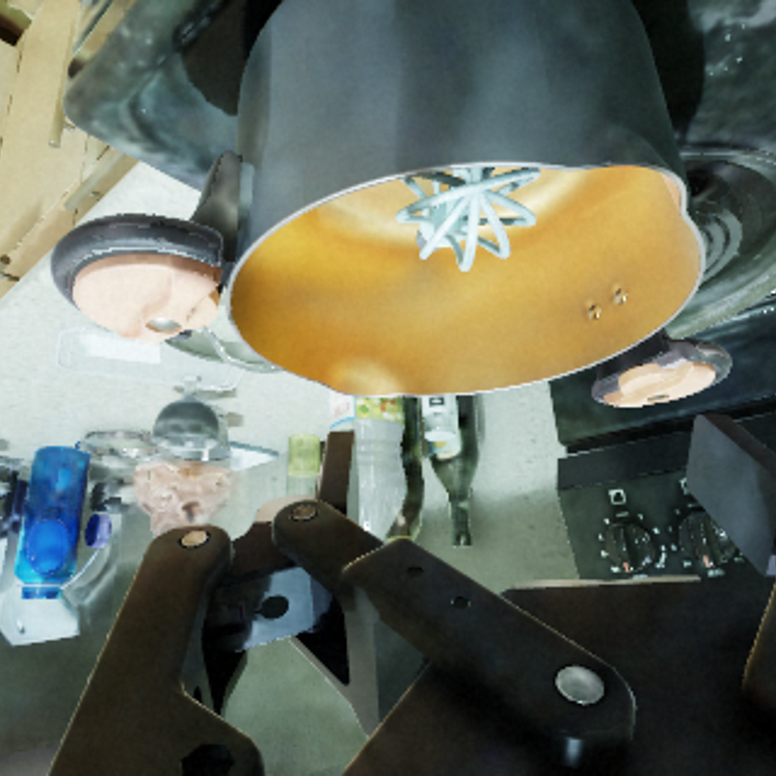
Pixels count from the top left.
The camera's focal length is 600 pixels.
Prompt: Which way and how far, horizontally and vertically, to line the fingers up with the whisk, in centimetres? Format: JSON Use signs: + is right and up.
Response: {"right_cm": -2, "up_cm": 5}

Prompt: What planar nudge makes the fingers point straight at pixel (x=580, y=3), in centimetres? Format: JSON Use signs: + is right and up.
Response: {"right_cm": 4, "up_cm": 13}

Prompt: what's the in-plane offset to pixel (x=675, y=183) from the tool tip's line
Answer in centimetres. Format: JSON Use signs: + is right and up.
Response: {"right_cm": 6, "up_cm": 6}

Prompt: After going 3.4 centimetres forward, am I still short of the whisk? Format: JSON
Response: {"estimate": true}

